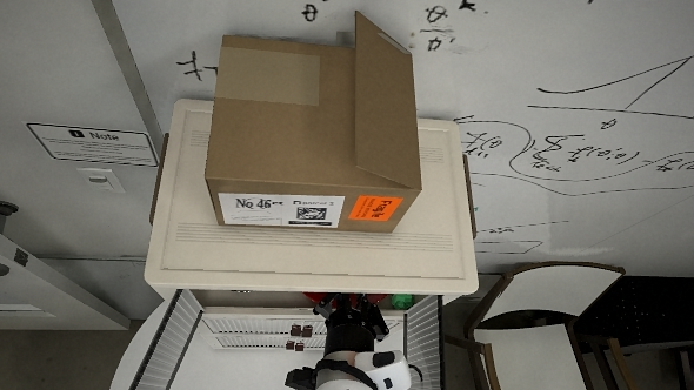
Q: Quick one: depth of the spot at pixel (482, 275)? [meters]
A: ~1.848 metres
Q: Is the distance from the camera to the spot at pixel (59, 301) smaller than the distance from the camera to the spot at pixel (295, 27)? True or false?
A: false
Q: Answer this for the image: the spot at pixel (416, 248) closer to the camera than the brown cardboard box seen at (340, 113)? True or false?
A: false
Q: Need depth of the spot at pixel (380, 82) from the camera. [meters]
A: ~0.573 metres
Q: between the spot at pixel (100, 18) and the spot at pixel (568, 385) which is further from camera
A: the spot at pixel (568, 385)
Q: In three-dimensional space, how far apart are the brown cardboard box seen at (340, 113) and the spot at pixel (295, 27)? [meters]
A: ~0.138 metres
